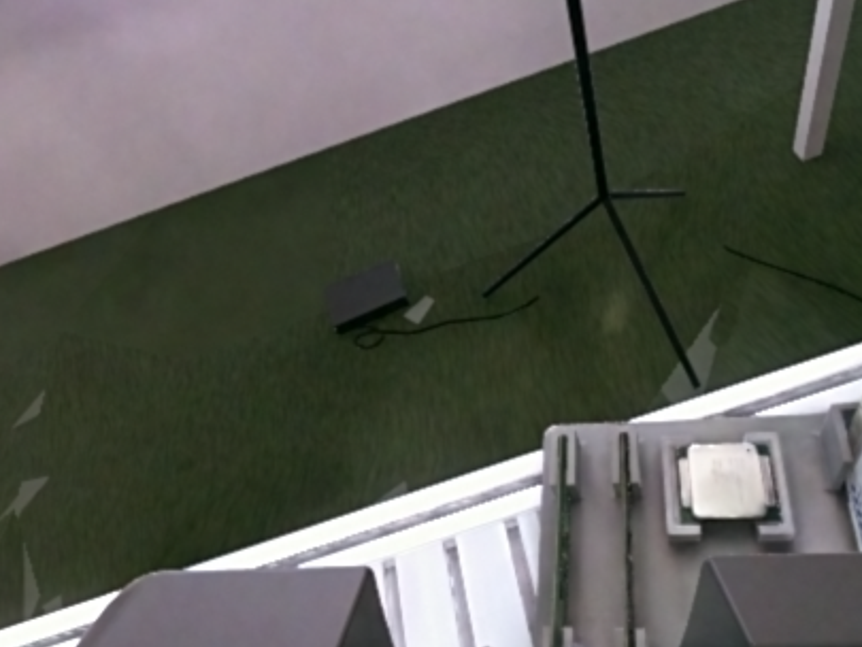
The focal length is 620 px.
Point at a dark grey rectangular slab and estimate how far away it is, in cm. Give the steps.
Pixel: (375, 286)
Endpoints: (327, 312), (404, 281)
Size in the image = √((404 - 327)² + (312 - 281)²) = 83 px
Physical size ≈ 21.6 cm
Depth = focal length · physical size / size in the image = 620 · 21.6 / 83 = 161.3 cm
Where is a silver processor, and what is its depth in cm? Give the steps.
Pixel: (703, 477)
Endpoints: (676, 485), (774, 481)
Size in the image = √((774 - 676)² + (485 - 481)²) = 98 px
Physical size ≈ 5.2 cm
Depth = focal length · physical size / size in the image = 620 · 5.2 / 98 = 32.9 cm
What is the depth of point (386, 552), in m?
0.388
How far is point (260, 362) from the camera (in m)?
1.641
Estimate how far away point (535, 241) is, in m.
1.659
